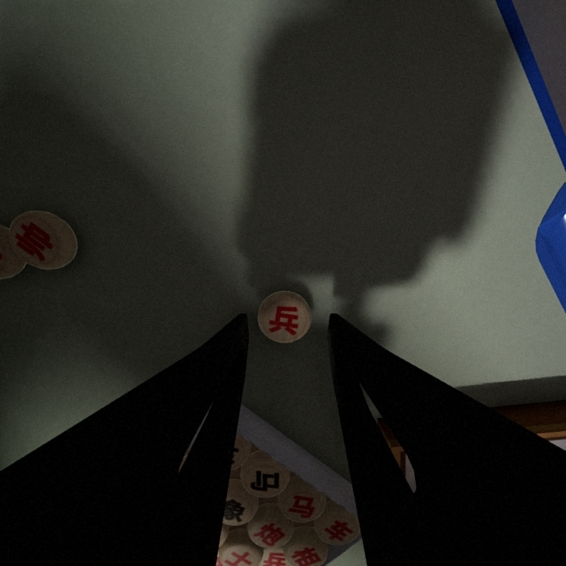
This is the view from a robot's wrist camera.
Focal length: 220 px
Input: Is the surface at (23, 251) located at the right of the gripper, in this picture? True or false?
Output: false
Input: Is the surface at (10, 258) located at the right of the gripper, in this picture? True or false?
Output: false
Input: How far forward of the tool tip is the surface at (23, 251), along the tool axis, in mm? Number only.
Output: 19
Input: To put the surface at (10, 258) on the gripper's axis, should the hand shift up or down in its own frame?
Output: up
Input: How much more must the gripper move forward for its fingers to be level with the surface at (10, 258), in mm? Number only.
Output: 19
